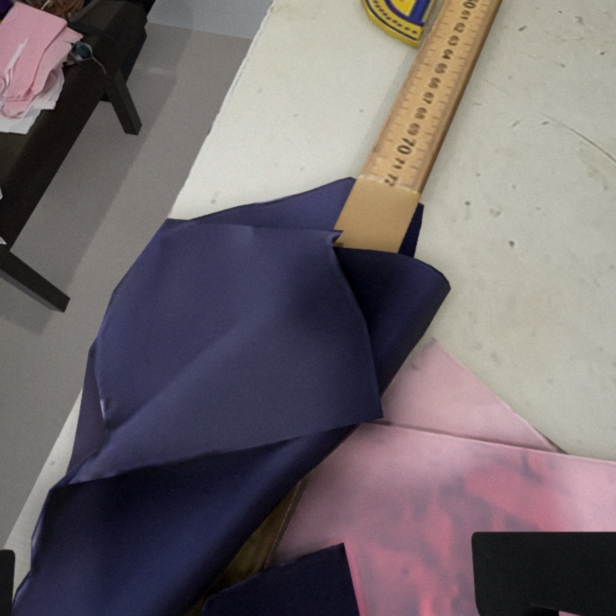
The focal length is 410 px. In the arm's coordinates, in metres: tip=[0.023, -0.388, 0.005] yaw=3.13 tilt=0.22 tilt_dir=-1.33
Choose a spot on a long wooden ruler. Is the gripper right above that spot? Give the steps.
Long wooden ruler: at (436, 69)
Going straight down, the gripper lands at: (255, 527)
Offset right in the picture ≈ 0.091 m
Offset up in the picture ≈ 0.200 m
Picture right, in the arm's axes = (cos(yaw), sin(yaw)) = (cos(3.13), sin(3.13)) = (-1.000, 0.012)
Picture up, in the arm's axes = (-sin(yaw), cos(yaw)) = (-0.012, -1.000)
Move = offset right · picture right + offset up · picture up = 0.091 · (-1.000, 0.012) + 0.200 · (-0.012, -1.000) = (-0.093, -0.199) m
New position = tip + move = (0.023, -0.388) + (-0.093, -0.199) = (-0.070, -0.587) m
Distance to move = √((-0.093)² + (-0.199)²) = 0.220 m
Lined up (within 0.02 m)? 0.220 ≥ 0.02, so no
